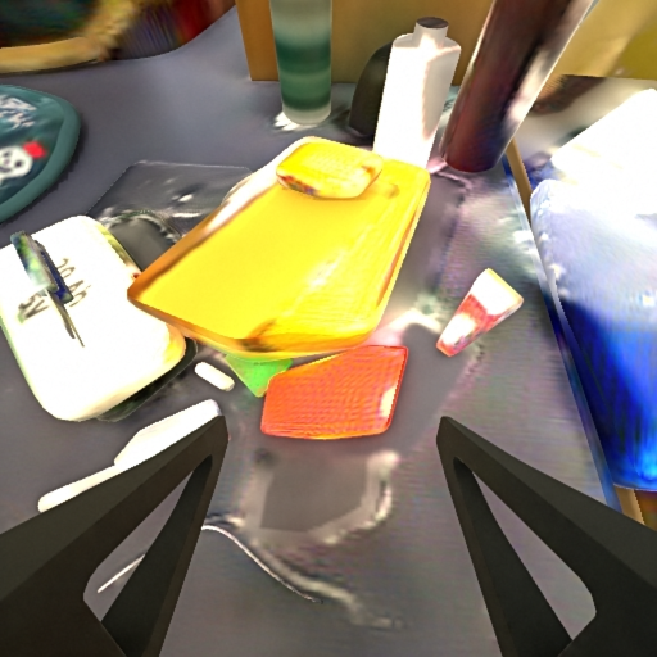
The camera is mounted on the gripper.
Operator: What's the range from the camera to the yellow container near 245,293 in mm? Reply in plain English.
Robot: Around 152 millimetres.
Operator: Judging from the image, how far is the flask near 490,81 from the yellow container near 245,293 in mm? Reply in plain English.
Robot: Around 250 millimetres.
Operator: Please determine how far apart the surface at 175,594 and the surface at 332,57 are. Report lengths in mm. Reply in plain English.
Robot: I get 481 millimetres.
